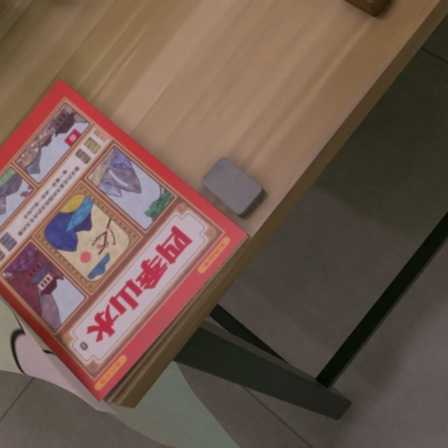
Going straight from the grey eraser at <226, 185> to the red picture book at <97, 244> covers 10 centimeters.
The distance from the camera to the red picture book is 59 centimeters.
